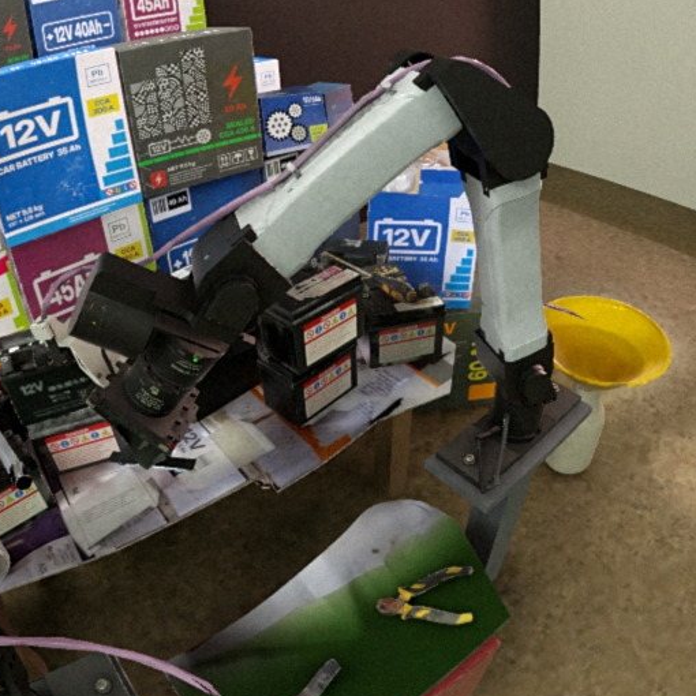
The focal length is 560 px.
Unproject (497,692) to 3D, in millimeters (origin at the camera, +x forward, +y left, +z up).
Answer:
(718, -233, -518)

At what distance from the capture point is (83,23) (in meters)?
0.967

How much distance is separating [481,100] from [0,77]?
54.4 cm

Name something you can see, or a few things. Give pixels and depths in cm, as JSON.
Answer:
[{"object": "dark grey carton", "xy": [180, 73], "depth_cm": 67.1}, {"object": "black battery", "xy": [305, 341], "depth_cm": 63.7}, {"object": "blue carton", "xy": [67, 139], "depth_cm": 61.9}]

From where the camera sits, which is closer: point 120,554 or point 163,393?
point 163,393

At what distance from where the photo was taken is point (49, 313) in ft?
2.307

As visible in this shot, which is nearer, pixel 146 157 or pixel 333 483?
pixel 146 157

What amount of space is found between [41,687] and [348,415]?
48.3 cm

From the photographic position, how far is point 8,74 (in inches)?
20.41

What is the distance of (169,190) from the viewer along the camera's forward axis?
74.8 cm

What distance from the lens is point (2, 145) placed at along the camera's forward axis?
557 millimetres

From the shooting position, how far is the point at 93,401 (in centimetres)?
46.3

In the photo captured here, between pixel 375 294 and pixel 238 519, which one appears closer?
pixel 375 294

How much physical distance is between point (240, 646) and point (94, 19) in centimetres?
120.2

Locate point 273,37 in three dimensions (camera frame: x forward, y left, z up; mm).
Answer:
(1461, 205, 911)

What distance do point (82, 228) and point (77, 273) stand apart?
249 millimetres

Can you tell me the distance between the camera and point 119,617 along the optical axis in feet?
2.677

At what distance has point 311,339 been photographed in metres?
0.644
